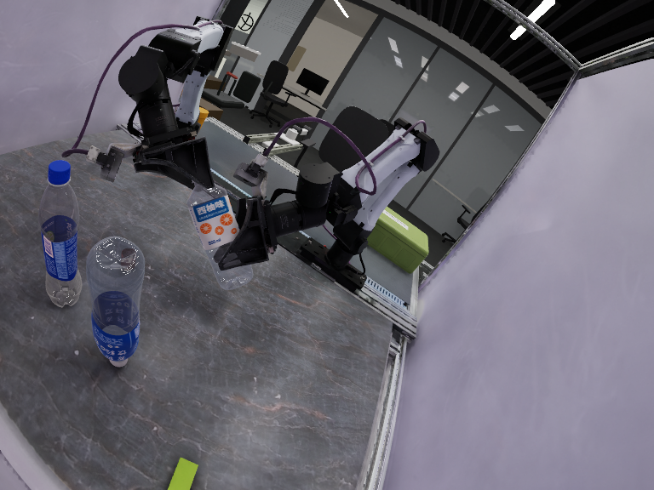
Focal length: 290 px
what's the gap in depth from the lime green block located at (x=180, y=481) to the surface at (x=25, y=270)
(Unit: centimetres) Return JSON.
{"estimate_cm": 6.6}
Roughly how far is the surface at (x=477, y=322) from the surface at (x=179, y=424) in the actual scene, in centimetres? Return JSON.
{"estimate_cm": 56.3}
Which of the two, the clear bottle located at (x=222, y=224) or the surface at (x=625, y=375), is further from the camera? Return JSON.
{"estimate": "clear bottle located at (x=222, y=224)"}
